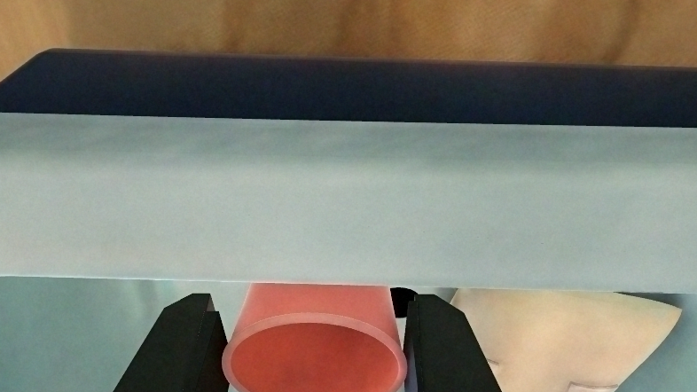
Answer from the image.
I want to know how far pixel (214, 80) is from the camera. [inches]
Around 4.7 inches.
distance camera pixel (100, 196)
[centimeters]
Looks like 7.1 centimeters.
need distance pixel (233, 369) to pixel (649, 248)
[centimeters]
Somewhere around 9.3 centimeters.
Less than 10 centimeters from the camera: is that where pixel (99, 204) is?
yep
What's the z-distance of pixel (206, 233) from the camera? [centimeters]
Pixel (206, 233) sits about 7.5 centimeters away.
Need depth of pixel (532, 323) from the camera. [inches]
The depth is 6.1 inches.
